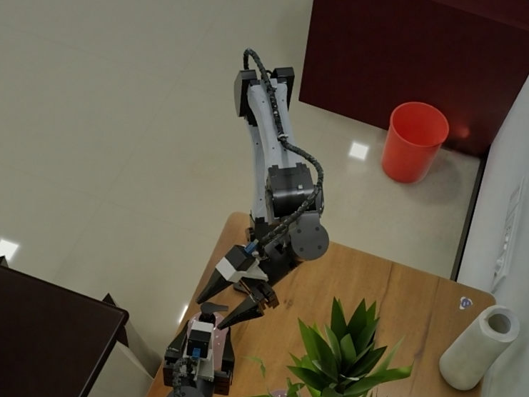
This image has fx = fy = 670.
Teleop here, how wide is the white cylinder so I can set the jaws (metres)? -> 0.08 m.
Quick one: depth of the white cylinder (metres)? -> 1.27 m.
is the red bucket thinner than 0.42 m across
Answer yes or no. -> Yes.
Length of the red bucket (metres)? -> 0.29 m.
